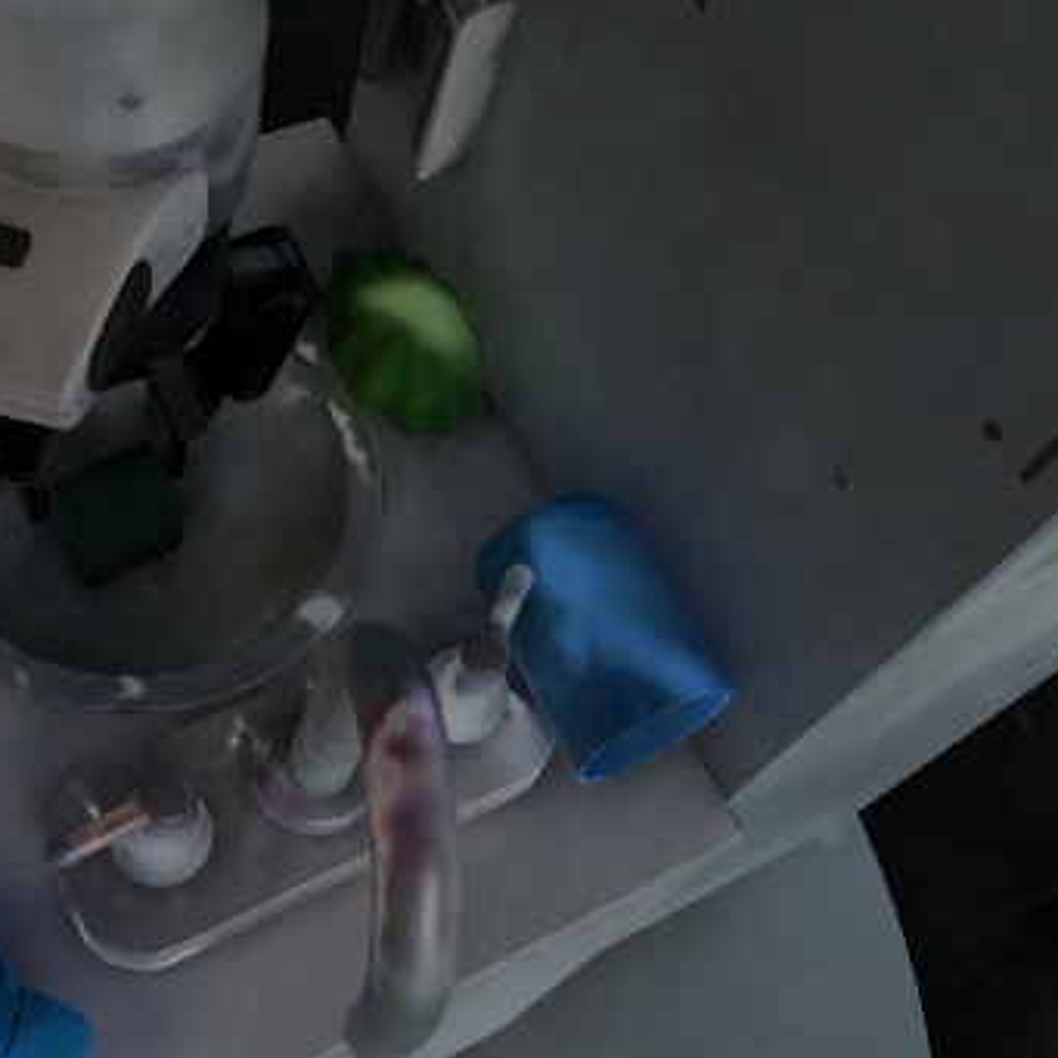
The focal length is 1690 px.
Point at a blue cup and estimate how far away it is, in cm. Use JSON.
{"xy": [572, 646], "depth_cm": 50.1}
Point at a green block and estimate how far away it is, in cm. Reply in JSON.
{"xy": [131, 516], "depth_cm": 57.4}
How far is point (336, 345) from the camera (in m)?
0.562
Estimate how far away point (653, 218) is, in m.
0.460
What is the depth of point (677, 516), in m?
0.509
